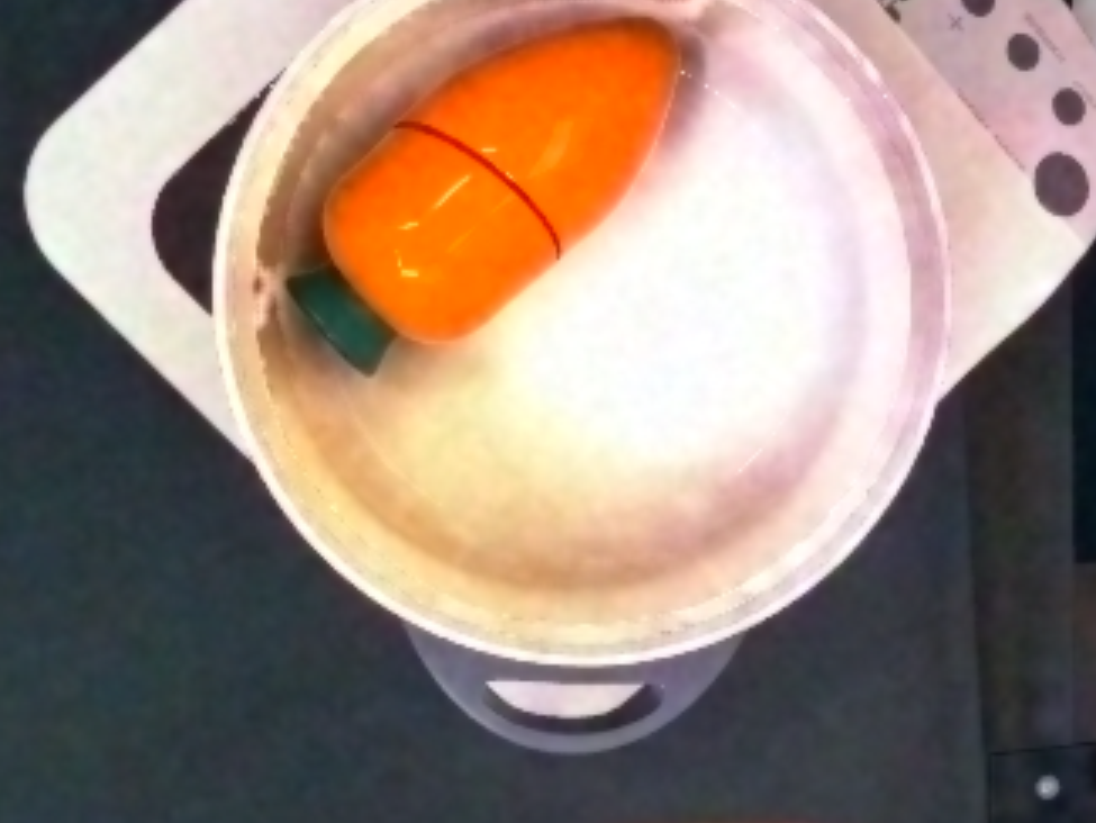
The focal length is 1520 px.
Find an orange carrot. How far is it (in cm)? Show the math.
Location: (426, 237)
Opposite edges: (324, 336), (495, 177)
Apparent size = sqrt((495 - 324)^2 + (336 - 177)^2) = 233 px
Physical size: about 4.0 cm
Depth = focal length * physical size / apparent size = 1520 * 4.0 / 233 = 26.1 cm
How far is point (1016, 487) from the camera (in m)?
0.354
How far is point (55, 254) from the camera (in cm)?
28.1
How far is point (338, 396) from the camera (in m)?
0.287
